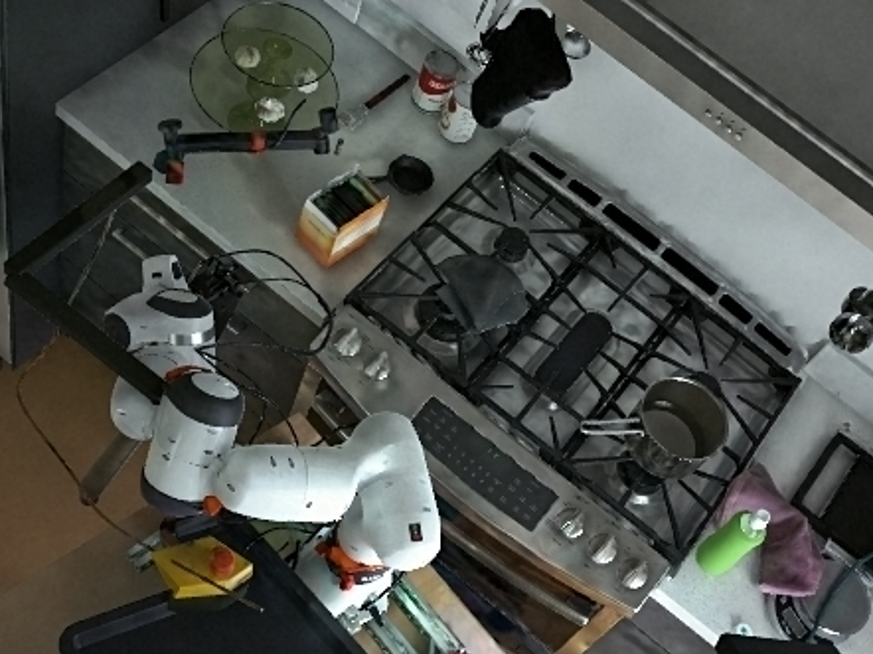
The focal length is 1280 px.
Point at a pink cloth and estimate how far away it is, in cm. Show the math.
Position in the image: (800, 560)
Endpoints: (732, 482), (813, 594)
Size in pixels = √((813 - 732)² + (594 - 482)²) = 138 px
Physical size ≈ 24.4 cm
Distance = focal length · physical size / size in pixels = 1280 · 24.4 / 138 = 226.3 cm
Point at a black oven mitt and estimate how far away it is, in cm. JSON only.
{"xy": [506, 81], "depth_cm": 212.7}
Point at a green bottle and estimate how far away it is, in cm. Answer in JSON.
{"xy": [741, 526], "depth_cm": 218.6}
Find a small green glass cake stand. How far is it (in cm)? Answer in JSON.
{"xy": [289, 46], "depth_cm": 239.1}
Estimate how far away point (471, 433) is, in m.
2.299
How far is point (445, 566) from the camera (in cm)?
261.4
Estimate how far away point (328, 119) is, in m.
1.973
